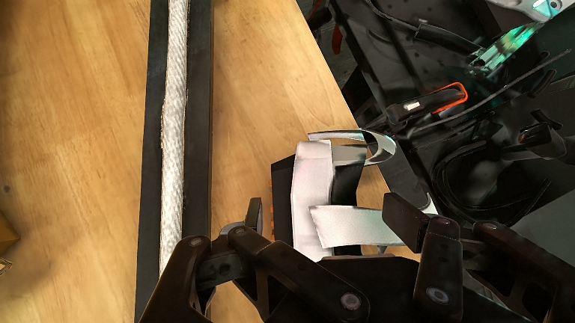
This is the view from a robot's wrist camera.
quick q: the straight black board at (194,205) under 20in from the cam? (Y/N)
Y

camera to the white strapped gear at (319,231) distance pls
(in inches) Just the number.
7.3

The white rope at (171,233) is less than 5in from camera, true? (Y/N)
N

distance camera the spot at (545,45)
(in inches) Just the number.
12.0

What's the z-distance of the spot at (61,95) from the camera? (in inches) Just the number.
11.3

What depth would a depth sensor at the camera report for the spot at (37,244)? (in inches) Just the number.
10.4

What's the camera's distance to the spot at (70,285)? (in inches) Just the number.
10.3

